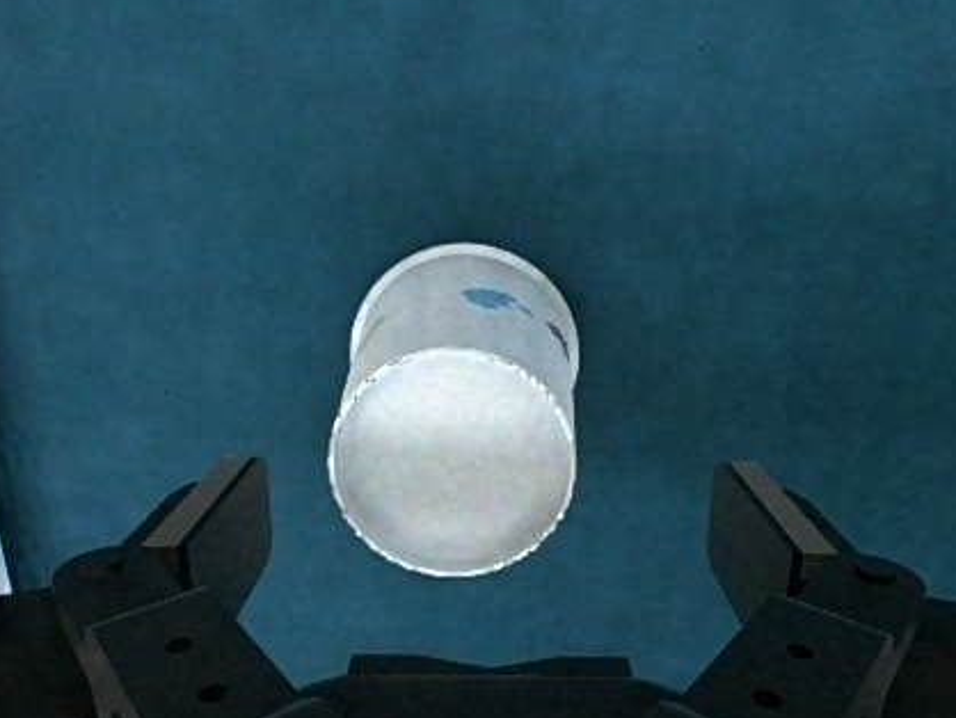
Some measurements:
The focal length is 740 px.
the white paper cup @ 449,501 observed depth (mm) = 167
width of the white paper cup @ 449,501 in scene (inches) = 1.9
